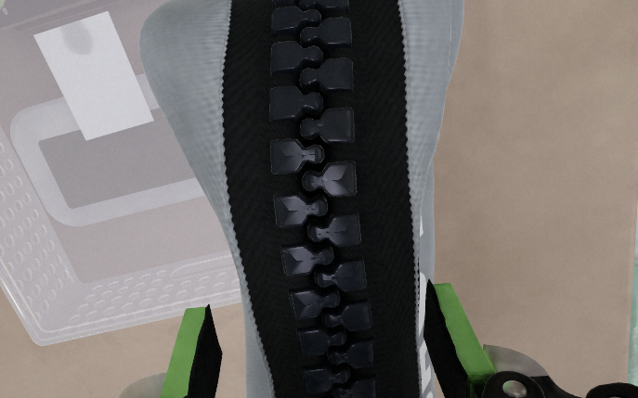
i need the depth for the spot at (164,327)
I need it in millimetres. 353 mm or so.
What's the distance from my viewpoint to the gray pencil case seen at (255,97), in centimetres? Somewhere near 8.1 cm.
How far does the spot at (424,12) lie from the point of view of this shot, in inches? Somewhere near 3.3 in.
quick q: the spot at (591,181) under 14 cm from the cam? No.
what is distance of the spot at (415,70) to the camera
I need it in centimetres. Around 7.9 cm.
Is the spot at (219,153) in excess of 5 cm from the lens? Yes.
